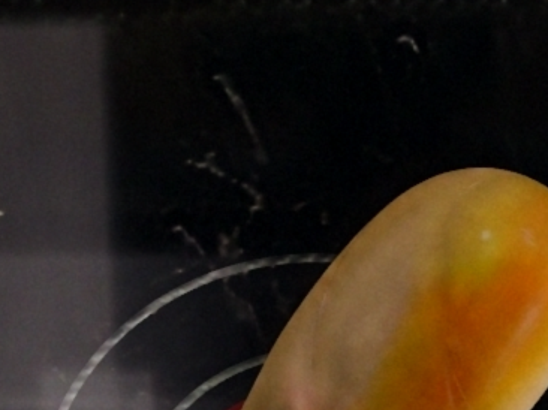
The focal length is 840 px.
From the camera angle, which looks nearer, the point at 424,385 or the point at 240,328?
the point at 424,385

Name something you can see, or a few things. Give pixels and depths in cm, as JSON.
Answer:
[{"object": "bread roll", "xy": [369, 353], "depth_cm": 10.3}]

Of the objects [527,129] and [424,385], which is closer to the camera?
[424,385]

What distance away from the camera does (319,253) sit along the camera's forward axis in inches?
5.04

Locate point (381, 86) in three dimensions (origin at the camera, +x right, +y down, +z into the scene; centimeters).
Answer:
(1.6, -1.8, 12.3)

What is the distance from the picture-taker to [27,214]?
0.131 m

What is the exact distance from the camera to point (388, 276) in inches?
4.09

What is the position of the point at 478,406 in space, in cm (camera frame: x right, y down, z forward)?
(2.5, 2.5, 10.3)

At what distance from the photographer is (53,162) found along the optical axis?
12.9 cm

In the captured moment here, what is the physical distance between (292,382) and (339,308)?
1.1cm

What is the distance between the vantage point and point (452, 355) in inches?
4.01

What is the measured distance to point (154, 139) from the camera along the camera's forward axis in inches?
5.00

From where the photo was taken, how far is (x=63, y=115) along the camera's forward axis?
12.8cm

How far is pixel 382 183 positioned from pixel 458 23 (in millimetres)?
26

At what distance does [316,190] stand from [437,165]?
0.019 meters

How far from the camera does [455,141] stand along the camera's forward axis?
123mm
